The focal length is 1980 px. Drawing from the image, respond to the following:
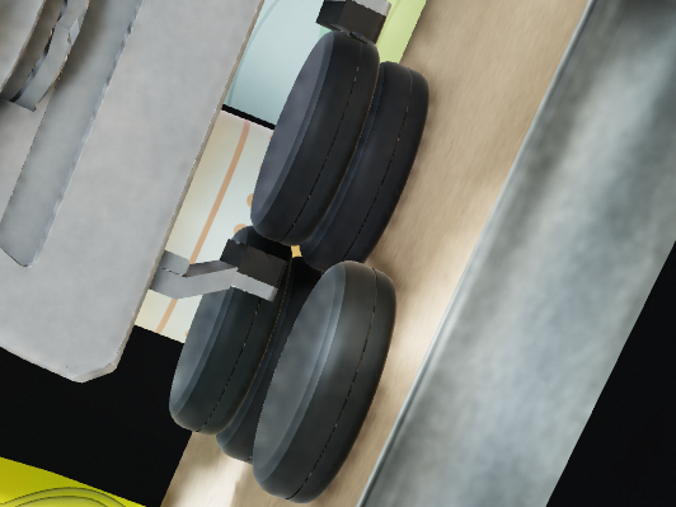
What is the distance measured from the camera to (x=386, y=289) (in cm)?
61.5

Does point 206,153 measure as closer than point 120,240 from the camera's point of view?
No

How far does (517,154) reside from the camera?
53.8cm

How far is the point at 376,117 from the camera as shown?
674 mm

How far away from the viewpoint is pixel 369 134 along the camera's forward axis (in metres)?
0.67

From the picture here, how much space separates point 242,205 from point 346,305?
0.636 ft

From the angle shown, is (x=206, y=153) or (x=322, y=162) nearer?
(x=322, y=162)

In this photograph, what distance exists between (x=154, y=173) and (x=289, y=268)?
96 millimetres

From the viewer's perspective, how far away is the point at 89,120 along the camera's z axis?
61.5cm

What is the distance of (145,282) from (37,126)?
0.06 m

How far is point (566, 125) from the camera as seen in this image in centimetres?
53.1

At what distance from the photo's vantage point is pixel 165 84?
2.038 ft

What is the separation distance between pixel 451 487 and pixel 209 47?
164 millimetres

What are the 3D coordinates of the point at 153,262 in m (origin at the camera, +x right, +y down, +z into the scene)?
(-0.059, 0.003, 0.628)

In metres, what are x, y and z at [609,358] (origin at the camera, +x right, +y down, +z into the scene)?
(0.075, 0.029, 0.551)

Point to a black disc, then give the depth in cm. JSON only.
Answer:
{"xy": [337, 323], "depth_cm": 59.9}

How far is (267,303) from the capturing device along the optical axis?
69.1 cm

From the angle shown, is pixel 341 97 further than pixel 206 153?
No
